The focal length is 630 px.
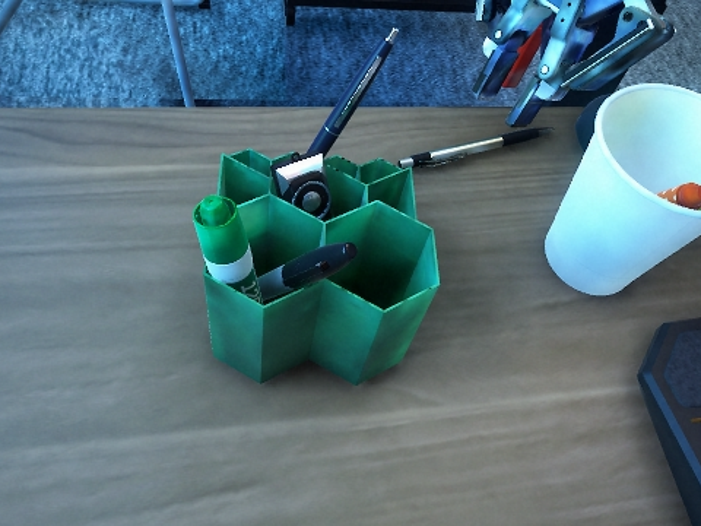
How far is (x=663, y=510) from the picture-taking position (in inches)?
12.99

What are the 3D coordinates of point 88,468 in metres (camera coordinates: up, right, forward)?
(-0.098, -0.125, 0.303)

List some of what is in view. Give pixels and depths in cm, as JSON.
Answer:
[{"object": "pen", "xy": [519, 135], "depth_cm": 44.8}, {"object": "white cup", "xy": [649, 142], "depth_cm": 37.0}]

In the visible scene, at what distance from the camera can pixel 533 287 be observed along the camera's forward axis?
15.46 inches

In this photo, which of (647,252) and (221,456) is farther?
(647,252)

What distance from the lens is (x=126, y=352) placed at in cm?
33.5

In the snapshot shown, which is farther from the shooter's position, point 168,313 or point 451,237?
point 451,237

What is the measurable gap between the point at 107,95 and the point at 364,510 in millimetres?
1323

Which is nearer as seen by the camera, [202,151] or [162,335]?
[162,335]

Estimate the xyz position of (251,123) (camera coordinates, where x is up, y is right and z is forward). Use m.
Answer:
(0.095, -0.067, 0.431)

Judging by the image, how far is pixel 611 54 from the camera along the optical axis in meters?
0.359

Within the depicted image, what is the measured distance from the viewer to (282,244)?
32.2 cm

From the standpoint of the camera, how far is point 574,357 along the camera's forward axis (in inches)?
14.59

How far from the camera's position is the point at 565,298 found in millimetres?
391

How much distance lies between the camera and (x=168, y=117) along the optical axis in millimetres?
424

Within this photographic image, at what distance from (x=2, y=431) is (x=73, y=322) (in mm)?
63

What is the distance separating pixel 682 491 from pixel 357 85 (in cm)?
27.2

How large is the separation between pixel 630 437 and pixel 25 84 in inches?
56.82
